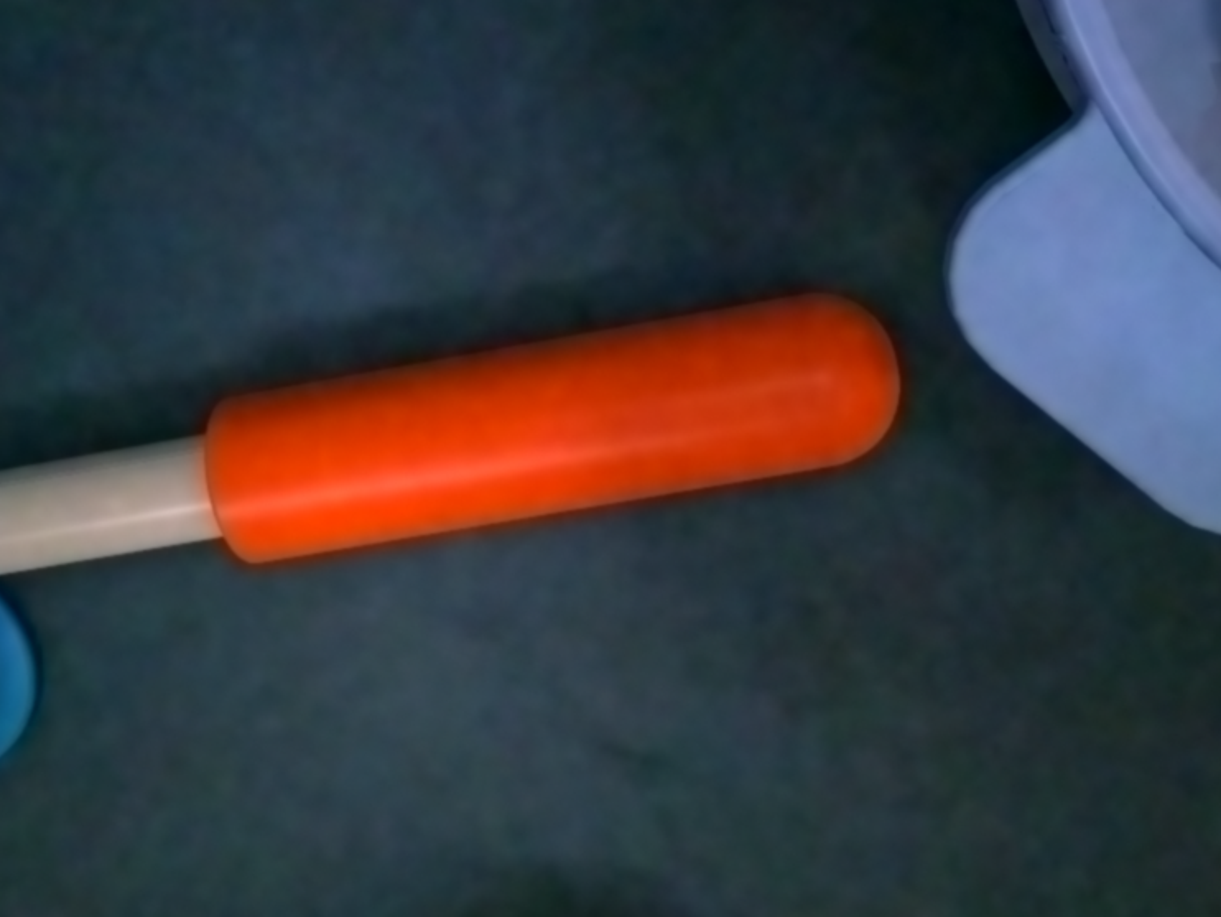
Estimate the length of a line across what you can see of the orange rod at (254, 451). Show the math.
Physical size: about 1.9 cm
Endpoints: (245, 393), (273, 559)
Size in pixels = sqrt((273 - 245)^2 + (559 - 393)^2) = 168 px
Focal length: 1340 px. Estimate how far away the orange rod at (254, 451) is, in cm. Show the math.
Distance = focal length * physical size / size in pixels = 1340 * 1.9 / 168 = 15.2 cm
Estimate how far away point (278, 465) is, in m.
0.15
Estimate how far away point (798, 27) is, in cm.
15.2
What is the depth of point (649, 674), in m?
0.18
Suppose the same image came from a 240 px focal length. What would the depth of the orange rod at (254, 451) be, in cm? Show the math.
Distance = focal length * physical size / size in pixels = 240 * 1.9 / 168 = 2.7 cm
